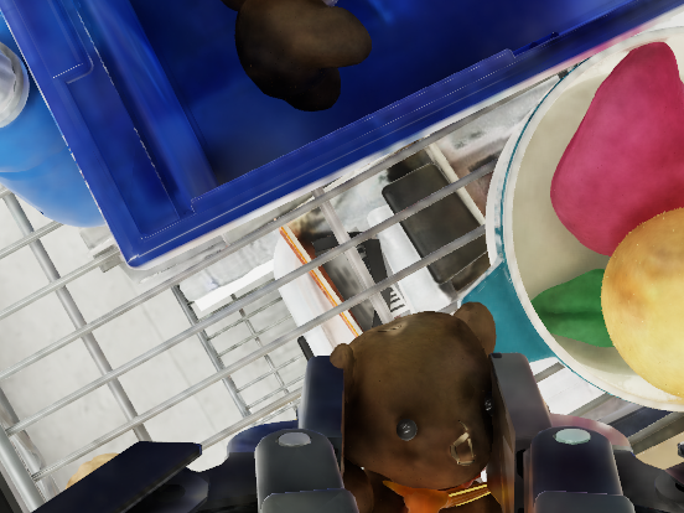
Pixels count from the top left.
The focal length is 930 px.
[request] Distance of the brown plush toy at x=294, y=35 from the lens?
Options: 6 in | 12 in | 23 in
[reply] 12 in
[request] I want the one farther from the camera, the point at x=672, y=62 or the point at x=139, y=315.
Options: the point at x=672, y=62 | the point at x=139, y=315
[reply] the point at x=139, y=315
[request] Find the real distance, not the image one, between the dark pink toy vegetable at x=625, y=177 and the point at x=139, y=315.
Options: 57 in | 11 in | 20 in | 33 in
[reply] 33 in
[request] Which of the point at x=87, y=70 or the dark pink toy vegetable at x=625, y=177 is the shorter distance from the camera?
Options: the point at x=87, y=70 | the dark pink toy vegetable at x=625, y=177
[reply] the point at x=87, y=70
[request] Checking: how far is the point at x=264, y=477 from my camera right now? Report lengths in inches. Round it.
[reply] 5 in
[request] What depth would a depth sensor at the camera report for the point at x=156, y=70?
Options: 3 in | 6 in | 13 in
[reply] 13 in
